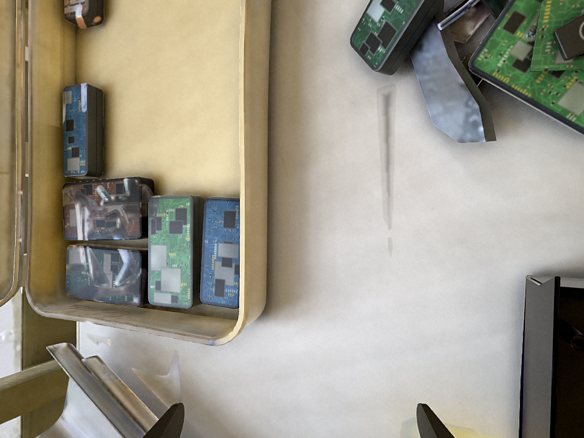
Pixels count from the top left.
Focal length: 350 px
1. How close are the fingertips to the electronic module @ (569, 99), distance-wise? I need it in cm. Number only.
18.3
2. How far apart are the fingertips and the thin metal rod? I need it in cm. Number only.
18.3
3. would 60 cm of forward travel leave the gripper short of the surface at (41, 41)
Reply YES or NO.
NO
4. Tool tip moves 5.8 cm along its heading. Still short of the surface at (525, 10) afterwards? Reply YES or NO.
YES
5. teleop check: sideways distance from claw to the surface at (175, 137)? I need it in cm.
9.9 to the left
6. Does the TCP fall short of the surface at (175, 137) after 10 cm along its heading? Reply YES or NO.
YES
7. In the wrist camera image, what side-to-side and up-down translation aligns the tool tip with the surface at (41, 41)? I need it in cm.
20.7 to the left, 11.8 up
